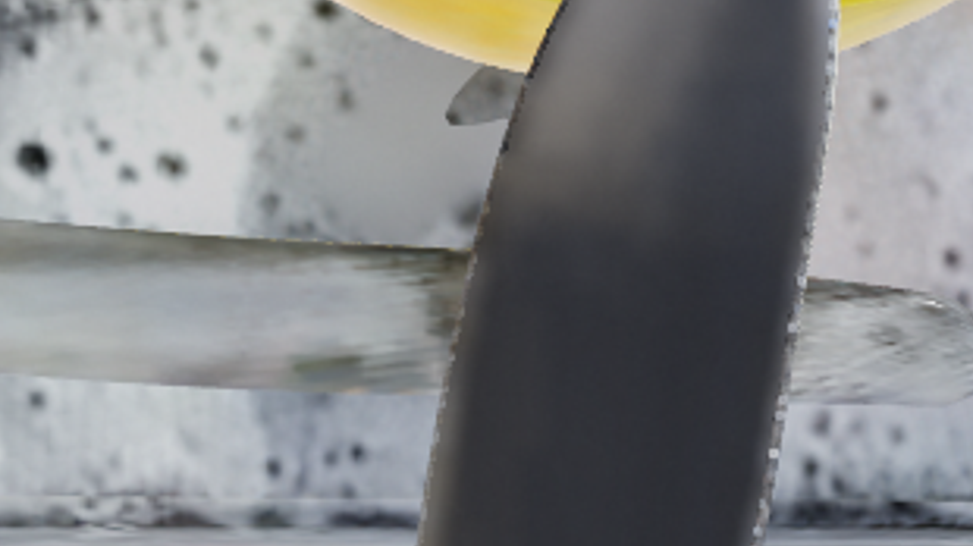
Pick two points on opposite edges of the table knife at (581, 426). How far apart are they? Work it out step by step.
Actual span ≈ 1.7 cm
Edge pixels: (439, 403), (778, 460)
Span in the image = √((778 − 439)² + (460 − 403)²) = 344 px
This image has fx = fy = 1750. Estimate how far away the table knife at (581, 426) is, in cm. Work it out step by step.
Depth = focal length × actual span ÷ span in the image = 1750 × 1.7 ÷ 344 = 8.6 cm
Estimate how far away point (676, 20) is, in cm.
7.7
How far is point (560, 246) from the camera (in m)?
0.082
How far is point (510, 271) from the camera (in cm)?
8.3
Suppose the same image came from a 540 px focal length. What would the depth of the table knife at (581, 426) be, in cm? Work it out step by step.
Depth = focal length × actual span ÷ span in the image = 540 × 1.7 ÷ 344 = 2.7 cm
